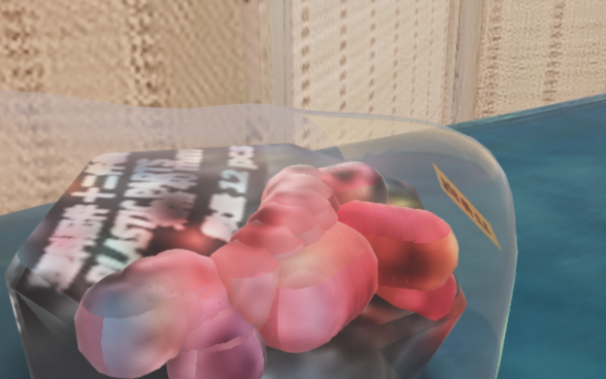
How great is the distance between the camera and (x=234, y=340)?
15.0cm

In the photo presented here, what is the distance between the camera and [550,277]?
252 mm

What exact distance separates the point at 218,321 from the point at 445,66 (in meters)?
0.747

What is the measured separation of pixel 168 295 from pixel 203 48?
285 millimetres

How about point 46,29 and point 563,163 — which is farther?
point 46,29

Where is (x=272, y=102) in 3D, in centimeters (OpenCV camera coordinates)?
(-1.8, -4.9, 42.7)

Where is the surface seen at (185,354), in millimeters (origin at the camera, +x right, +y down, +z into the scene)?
(-23, 33, 149)

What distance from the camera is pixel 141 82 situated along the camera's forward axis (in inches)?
16.40

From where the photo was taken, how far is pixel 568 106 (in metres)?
0.418

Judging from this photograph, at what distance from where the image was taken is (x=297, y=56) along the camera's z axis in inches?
17.54

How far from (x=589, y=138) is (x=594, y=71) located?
0.575 metres

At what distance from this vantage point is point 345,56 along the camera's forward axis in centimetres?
52.5

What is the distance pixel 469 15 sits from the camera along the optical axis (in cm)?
86.3

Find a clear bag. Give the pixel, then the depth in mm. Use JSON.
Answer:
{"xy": [193, 292], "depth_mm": 147}

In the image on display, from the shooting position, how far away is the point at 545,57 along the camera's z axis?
89.1 centimetres

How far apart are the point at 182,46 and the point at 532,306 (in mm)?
248
